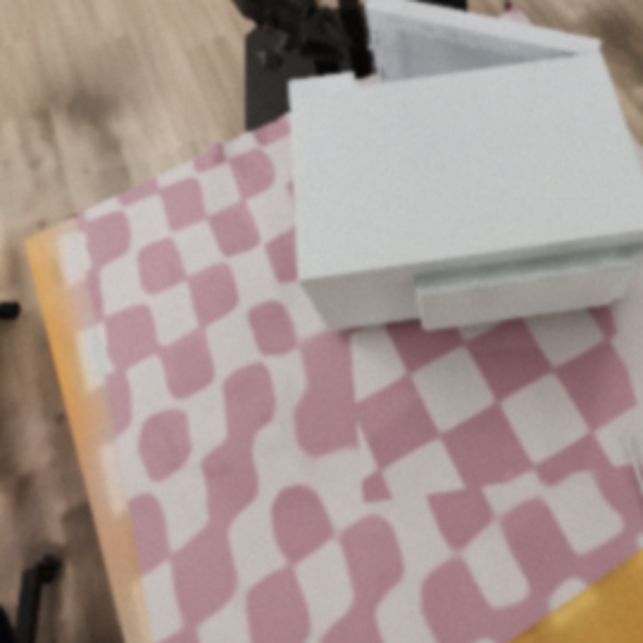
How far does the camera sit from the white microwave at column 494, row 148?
81.8 centimeters
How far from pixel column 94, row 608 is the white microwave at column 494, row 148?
147.9 centimeters
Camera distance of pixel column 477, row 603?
93.9 centimeters
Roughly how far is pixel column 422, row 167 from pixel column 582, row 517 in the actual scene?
51.0 centimeters
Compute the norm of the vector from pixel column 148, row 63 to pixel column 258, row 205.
138.1 centimeters
